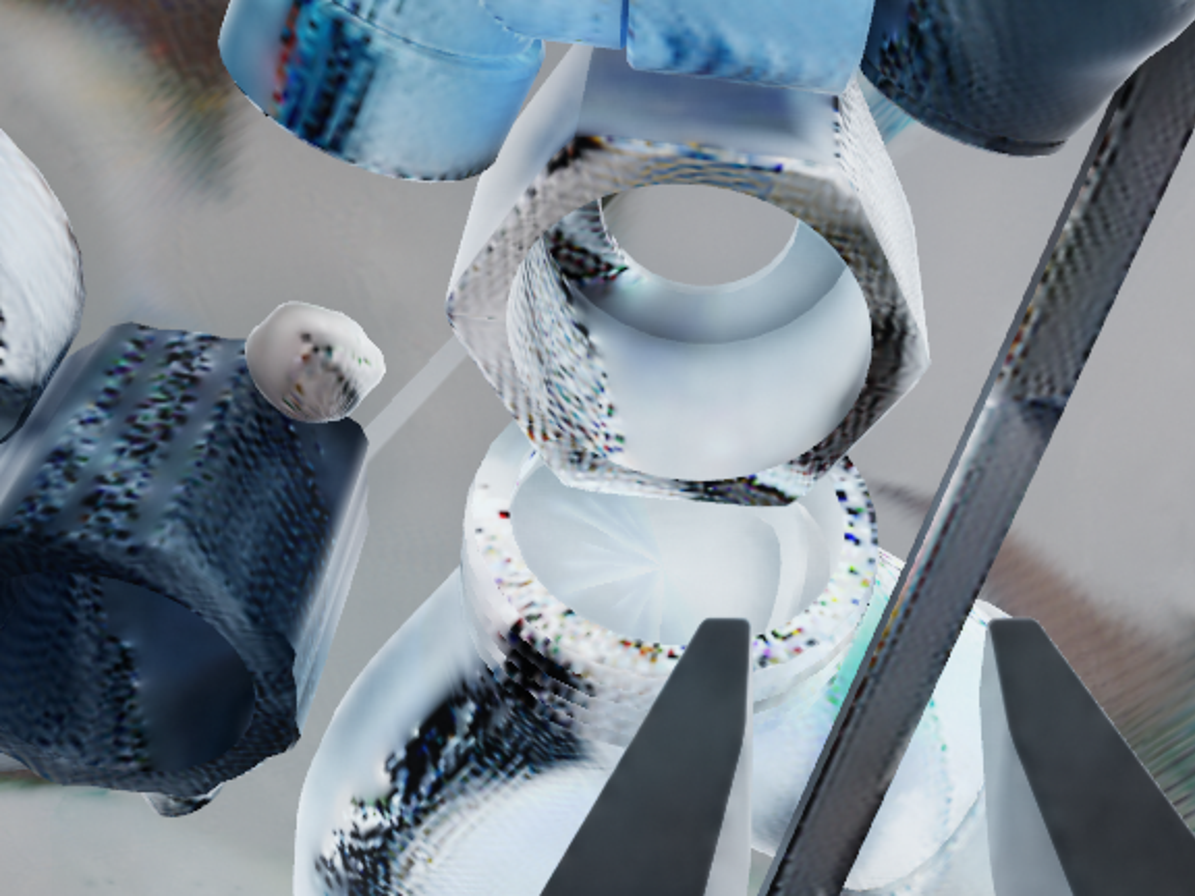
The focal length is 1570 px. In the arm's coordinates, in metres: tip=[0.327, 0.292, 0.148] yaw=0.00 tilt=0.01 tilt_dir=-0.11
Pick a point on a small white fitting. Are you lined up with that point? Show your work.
Small white fitting: pixel (318, 347)
Where the gripper would land: (844, 257)
Error right in the image ≈ -0.061 m
Error up in the image ≈ -0.006 m
Image right, in the arm's axes = (cos(yaw), sin(yaw)) = (cos(0.00), sin(0.00)) = (1.000, 0.000)
Image up, in the arm's axes = (-sin(yaw), cos(yaw)) = (0.000, 1.000)
Move = error right × image right + error up × image up = -0.061 × (1.000, 0.000) + (-0.006) × (0.000, 1.000) = (-0.061, -0.006) m
New position = tip + move = (0.327, 0.292) + (-0.061, -0.006) = (0.266, 0.286) m
Length of the move = √((-0.061)² + (-0.006)²) = 0.061 m
Lined up (within 0.02 m)? 0.061 ≥ 0.02, so no
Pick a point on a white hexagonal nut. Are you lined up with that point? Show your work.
White hexagonal nut: pixel (797, 380)
Where the gripper would land: (844, 257)
Error right in the image ≈ -0.005 m
Error up in the image ≈ -0.010 m
Image right, in the arm's axes = (cos(yaw), sin(yaw)) = (cos(0.00), sin(0.00)) = (1.000, 0.000)
Image up, in the arm's axes = (-sin(yaw), cos(yaw)) = (0.000, 1.000)
Move = error right × image right + error up × image up = -0.005 × (1.000, 0.000) + (-0.010) × (0.000, 1.000) = (-0.005, -0.010) m
New position = tip + move = (0.327, 0.292) + (-0.005, -0.010) = (0.322, 0.282) m
Length of the move = √((-0.005)² + (-0.010)²) = 0.011 m
Lined up (within 0.02 m)? 0.011 < 0.02, so yes
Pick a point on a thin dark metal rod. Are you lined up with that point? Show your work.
Thin dark metal rod: pixel (990, 459)
Where the gripper would land: (844, 257)
Error right in the image ≈ 0.016 m
Error up in the image ≈ -0.010 m
Image right, in the arm's axes = (cos(yaw), sin(yaw)) = (cos(0.00), sin(0.00)) = (1.000, 0.000)
Image up, in the arm's axes = (-sin(yaw), cos(yaw)) = (0.000, 1.000)
Move = error right × image right + error up × image up = 0.016 × (1.000, 0.000) + (-0.010) × (0.000, 1.000) = (0.016, -0.010) m
New position = tip + move = (0.327, 0.292) + (0.016, -0.010) = (0.343, 0.282) m
Length of the move = √(0.016² + (-0.010)²) = 0.019 m
Lined up (within 0.02 m)? 0.019 < 0.02, so yes
